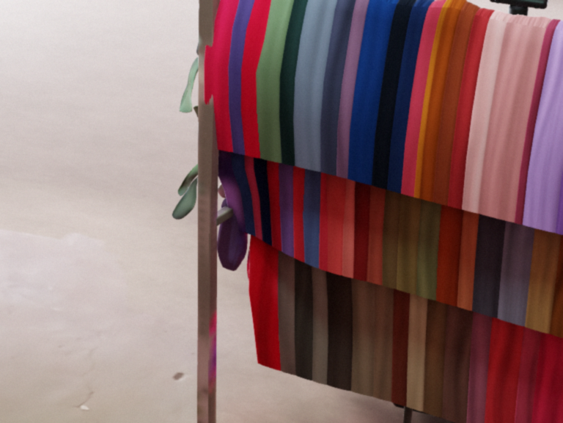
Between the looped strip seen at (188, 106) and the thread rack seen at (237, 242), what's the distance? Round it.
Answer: 0.5 metres
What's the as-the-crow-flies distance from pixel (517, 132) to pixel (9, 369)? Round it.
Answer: 2.3 metres
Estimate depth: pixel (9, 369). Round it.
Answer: 4.8 metres
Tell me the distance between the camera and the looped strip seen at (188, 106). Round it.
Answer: 3.6 metres
